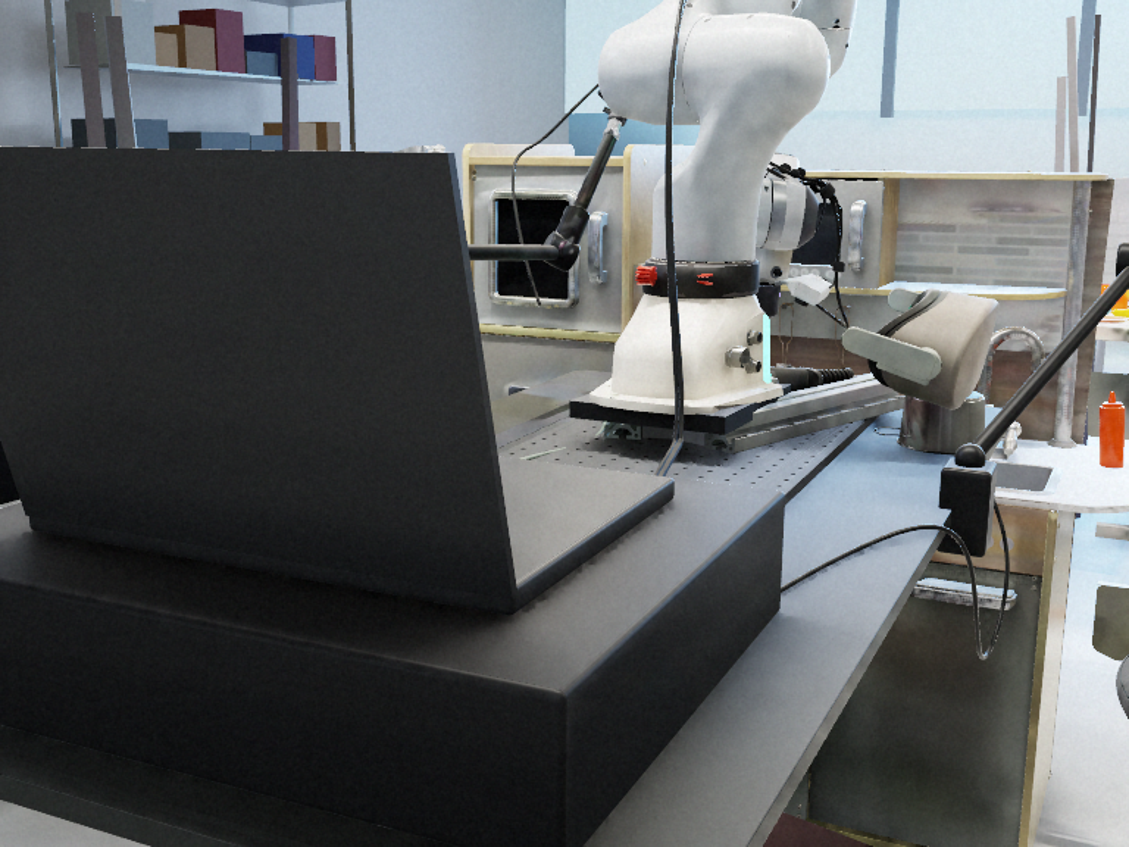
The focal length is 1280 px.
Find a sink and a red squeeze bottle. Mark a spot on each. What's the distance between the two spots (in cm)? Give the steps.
Sink: at (1044, 477), depth ≈ 187.4 cm
Red squeeze bottle: at (1113, 441), depth ≈ 186.0 cm
Gap across the image ≈ 10.8 cm
Depth gap = 187.4 - 186.0 = 1.4 cm
Straight-line distance = sqrt(gap across the image^2 + depth gap^2) = sqrt(10.8^2 + 1.4^2) = 10.9 cm
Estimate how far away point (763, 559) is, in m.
0.845
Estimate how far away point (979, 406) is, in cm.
136.1
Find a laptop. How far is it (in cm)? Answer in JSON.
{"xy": [271, 303], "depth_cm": 61.8}
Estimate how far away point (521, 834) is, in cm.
58.0
